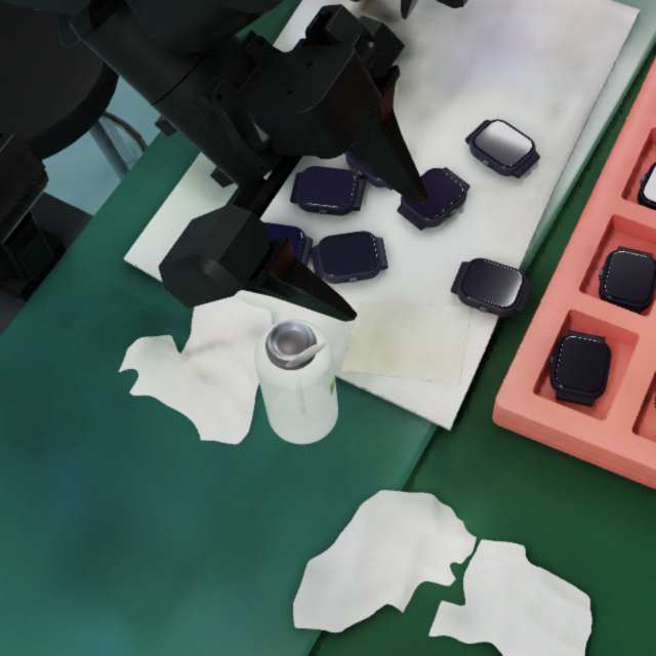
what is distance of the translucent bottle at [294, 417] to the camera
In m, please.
0.829 m.

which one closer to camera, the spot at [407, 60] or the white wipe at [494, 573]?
The white wipe at [494, 573].

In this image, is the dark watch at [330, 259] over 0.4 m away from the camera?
Yes.

